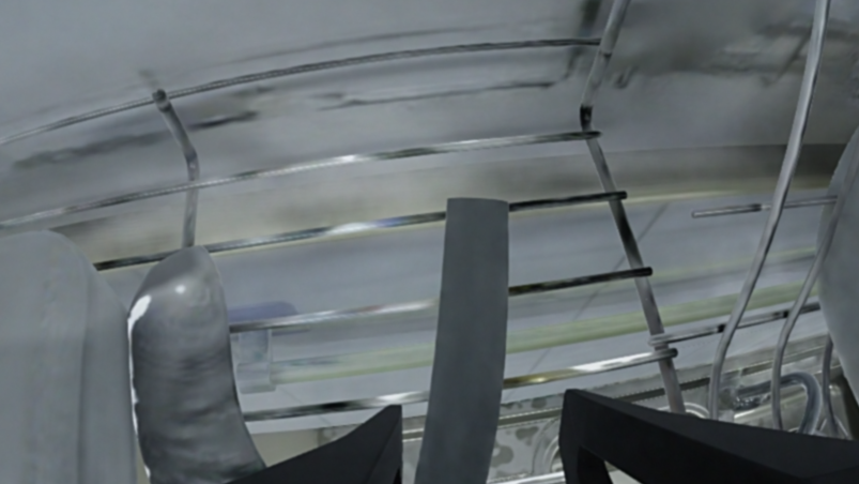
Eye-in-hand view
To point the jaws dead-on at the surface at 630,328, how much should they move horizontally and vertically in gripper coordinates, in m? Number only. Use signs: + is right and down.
+0.115, +0.058
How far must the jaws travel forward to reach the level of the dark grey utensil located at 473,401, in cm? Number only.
1.8
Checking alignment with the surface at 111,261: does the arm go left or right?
left
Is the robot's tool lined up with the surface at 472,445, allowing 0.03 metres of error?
yes
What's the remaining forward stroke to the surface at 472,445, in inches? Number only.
0.4
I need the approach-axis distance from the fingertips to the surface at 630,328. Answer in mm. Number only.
191
